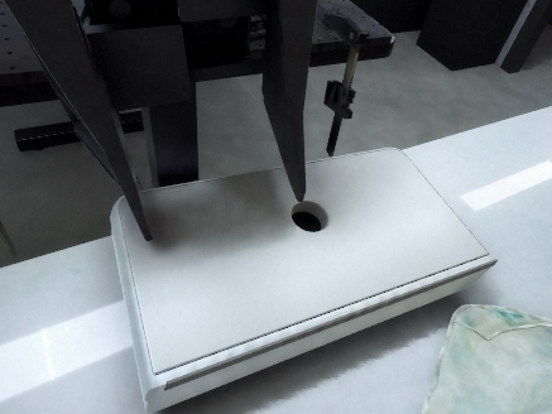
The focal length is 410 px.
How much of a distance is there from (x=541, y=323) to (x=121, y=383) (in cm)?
20.7

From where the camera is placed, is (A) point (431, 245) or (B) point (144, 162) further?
(B) point (144, 162)

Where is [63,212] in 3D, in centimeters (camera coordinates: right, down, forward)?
(-62.7, 1.6, 130.5)

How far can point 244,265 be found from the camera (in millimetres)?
191

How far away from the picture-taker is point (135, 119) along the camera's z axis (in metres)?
1.559

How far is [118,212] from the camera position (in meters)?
0.204

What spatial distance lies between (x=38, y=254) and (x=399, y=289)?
48.54 inches

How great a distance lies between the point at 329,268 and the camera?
0.195m

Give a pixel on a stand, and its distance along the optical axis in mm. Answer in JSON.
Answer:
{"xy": [263, 272], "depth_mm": 190}

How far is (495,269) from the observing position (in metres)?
0.236

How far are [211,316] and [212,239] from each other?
1.56 inches

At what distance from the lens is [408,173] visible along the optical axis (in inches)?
9.79

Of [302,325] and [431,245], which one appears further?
[431,245]

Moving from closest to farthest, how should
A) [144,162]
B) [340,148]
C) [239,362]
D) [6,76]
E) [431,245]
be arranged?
[239,362]
[431,245]
[6,76]
[144,162]
[340,148]

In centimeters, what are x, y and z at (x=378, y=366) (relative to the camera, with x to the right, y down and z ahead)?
(4.9, 7.5, 19.0)

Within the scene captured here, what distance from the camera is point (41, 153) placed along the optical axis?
146.1cm

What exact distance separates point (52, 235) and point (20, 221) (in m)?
0.107

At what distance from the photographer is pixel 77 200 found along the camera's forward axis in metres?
1.343
